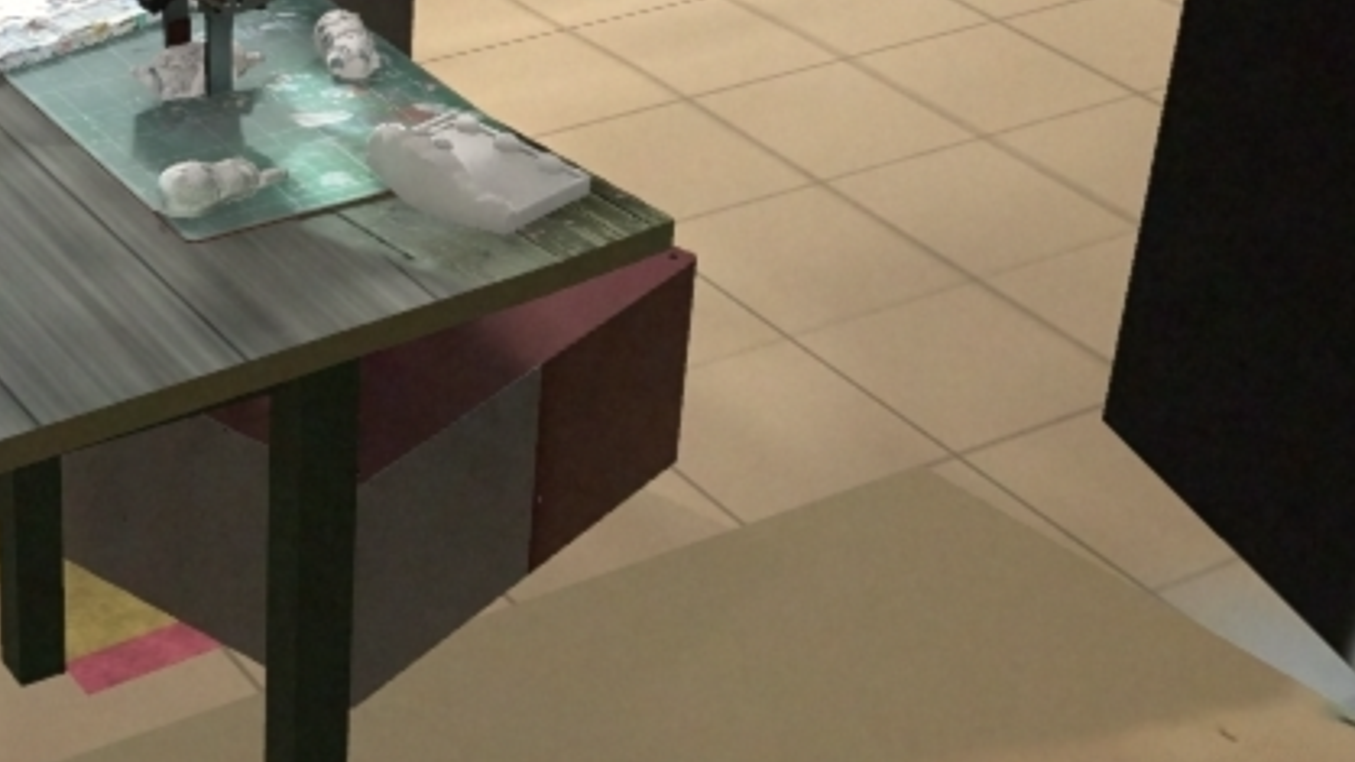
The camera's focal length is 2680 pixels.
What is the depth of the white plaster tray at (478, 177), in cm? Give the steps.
Actual size ≈ 14.5 cm
Edges: (373, 129), (550, 211)
Apparent size = √((550 - 373)² + (211 - 129)²) = 195 px
Depth = focal length × actual size / apparent size = 2680 × 14.5 / 195 = 199.3 cm
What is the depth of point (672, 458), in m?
2.91
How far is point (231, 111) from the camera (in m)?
2.10
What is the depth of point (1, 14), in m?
2.24
